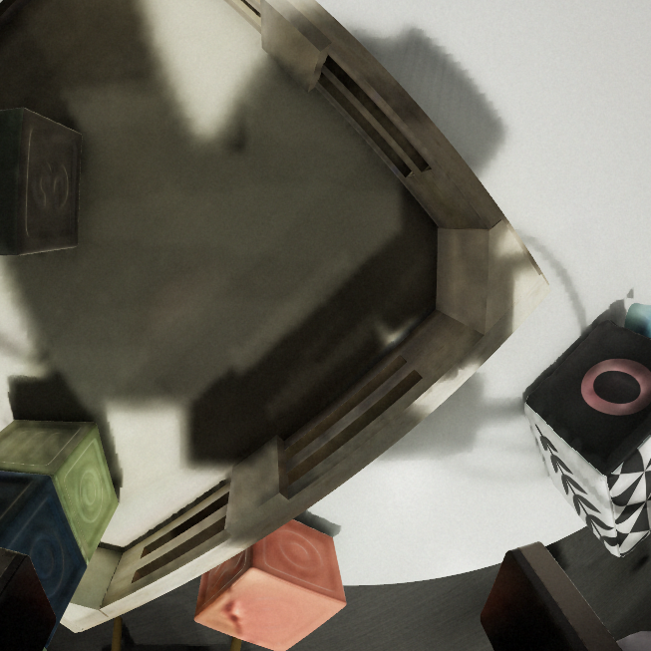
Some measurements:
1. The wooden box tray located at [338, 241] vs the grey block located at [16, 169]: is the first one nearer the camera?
no
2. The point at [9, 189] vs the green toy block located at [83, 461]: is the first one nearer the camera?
yes
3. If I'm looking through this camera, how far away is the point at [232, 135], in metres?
around 0.167m
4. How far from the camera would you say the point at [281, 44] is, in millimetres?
around 139mm
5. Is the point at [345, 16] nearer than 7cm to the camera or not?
no
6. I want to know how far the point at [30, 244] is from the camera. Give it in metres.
around 0.124m
